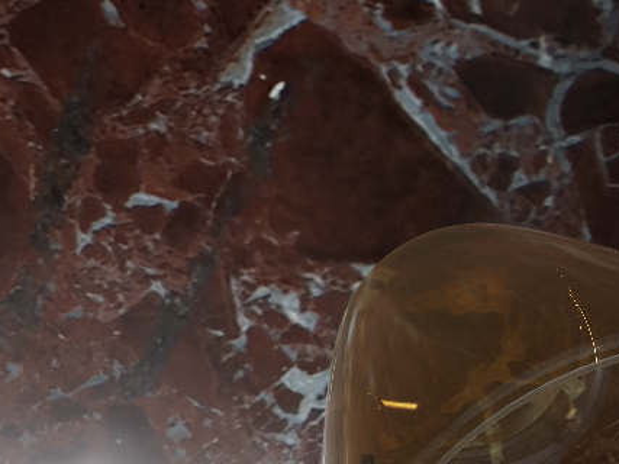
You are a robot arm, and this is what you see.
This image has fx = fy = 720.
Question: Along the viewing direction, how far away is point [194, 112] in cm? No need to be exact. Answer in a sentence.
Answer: In this image, the depth of point [194, 112] is roughly 21 centimeters.

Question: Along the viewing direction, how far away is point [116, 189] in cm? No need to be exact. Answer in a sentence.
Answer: In this image, the depth of point [116, 189] is roughly 21 centimeters.

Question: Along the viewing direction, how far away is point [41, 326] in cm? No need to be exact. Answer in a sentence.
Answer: In this image, the depth of point [41, 326] is roughly 22 centimeters.

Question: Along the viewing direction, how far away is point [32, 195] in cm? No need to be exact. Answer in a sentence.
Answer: In this image, the depth of point [32, 195] is roughly 21 centimeters.

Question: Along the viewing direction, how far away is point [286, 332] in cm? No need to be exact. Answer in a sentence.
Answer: In this image, the depth of point [286, 332] is roughly 22 centimeters.

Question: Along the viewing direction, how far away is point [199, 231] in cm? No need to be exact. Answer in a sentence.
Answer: In this image, the depth of point [199, 231] is roughly 21 centimeters.

